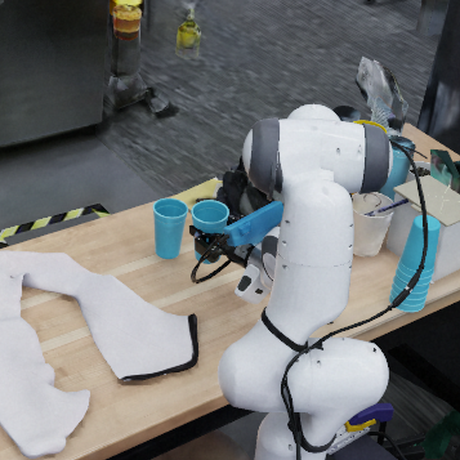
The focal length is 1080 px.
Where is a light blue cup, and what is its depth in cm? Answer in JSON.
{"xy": [210, 211], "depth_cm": 218.2}
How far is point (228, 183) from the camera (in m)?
2.461
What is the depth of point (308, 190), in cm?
148.8
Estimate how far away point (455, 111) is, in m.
3.022
